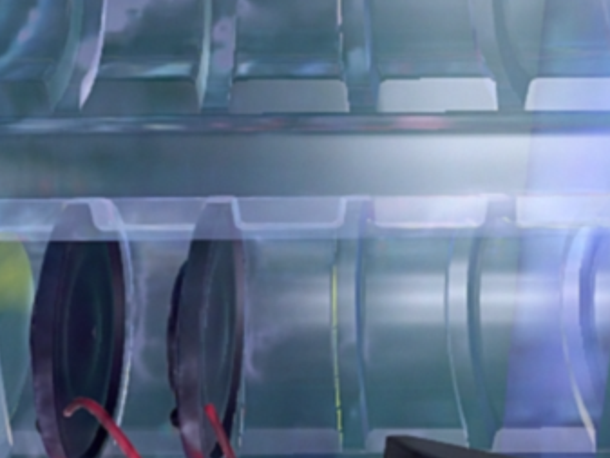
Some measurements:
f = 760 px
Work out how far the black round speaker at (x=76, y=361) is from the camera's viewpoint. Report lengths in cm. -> Depth: 10.9 cm.
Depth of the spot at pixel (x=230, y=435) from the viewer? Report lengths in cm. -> Looks like 12.3 cm.
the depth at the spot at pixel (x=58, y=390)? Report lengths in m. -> Looks like 0.097 m.
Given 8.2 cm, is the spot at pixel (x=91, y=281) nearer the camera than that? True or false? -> False.
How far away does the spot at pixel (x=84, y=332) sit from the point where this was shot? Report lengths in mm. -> It's roughly 110 mm from the lens.
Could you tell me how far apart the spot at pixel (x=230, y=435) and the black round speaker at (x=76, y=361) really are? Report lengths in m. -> About 0.029 m.
